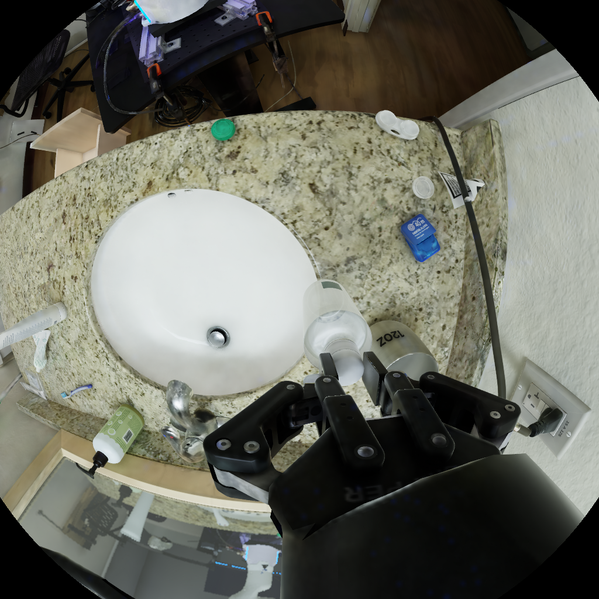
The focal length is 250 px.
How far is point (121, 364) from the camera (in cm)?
37.6
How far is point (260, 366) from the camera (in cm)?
47.5
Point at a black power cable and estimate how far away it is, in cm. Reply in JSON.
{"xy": [478, 236], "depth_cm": 19.6}
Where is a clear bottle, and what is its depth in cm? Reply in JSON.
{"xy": [340, 317], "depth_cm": 18.5}
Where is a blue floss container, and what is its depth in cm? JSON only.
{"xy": [419, 247], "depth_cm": 29.7}
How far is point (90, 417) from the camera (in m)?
0.410
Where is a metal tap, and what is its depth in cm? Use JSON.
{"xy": [192, 422], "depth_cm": 31.9}
